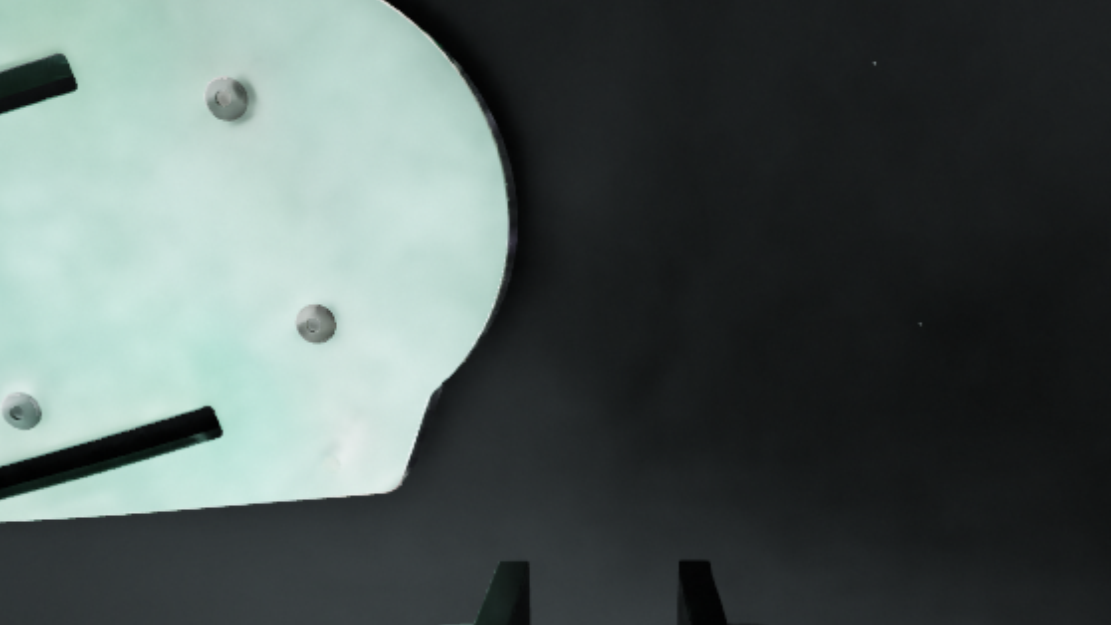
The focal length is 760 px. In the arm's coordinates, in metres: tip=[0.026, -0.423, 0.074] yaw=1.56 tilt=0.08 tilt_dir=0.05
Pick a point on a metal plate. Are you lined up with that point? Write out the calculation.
Metal plate: pixel (166, 223)
Going straight down, the gripper lands at: (610, 469)
Gap right in the picture: about -0.135 m
Gap up in the picture: about 0.087 m
Picture right, in the arm's axes = (cos(yaw), sin(yaw)) = (cos(1.56), sin(1.56)) = (0.011, 1.000)
Picture up, in the arm's axes = (-sin(yaw), cos(yaw)) = (-1.000, 0.011)
Move = gap right * picture right + gap up * picture up = -0.135 * (0.011, 1.000) + 0.087 * (-1.000, 0.011) = (-0.088, -0.134) m
Target = tip + move = (0.026, -0.423) + (-0.088, -0.134) = (-0.062, -0.557) m
Length of the move = sqrt((-0.088)^2 + (-0.134)^2) = 0.160 m
Lined up (within 0.02 m)? 0.160 >= 0.02, so no
